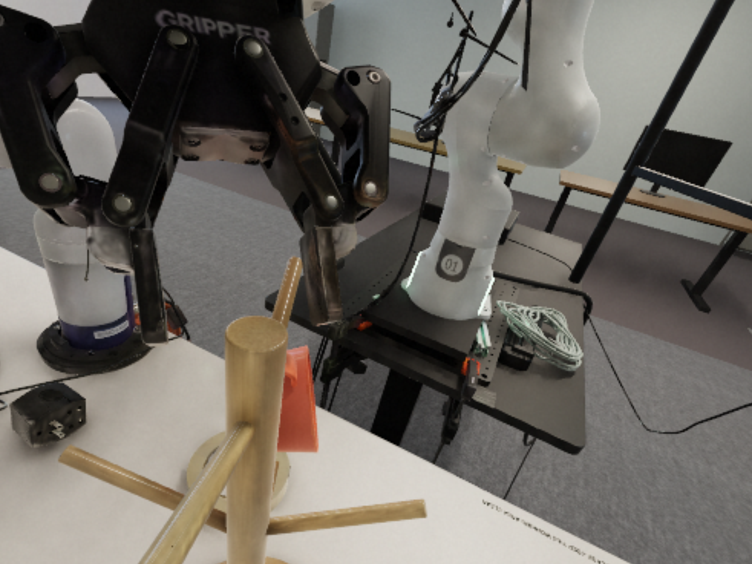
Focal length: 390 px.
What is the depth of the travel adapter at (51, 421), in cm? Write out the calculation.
True span ≈ 6.9 cm
Endpoints: (38, 387), (59, 441)
Span in pixels = √((59 − 38)² + (441 − 387)²) = 58 px
Distance from the camera = focal length × true span ÷ span in pixels = 390 × 6.9 ÷ 58 = 46.4 cm
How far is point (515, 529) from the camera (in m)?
0.479
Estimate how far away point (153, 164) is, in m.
0.125
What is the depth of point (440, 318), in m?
0.733
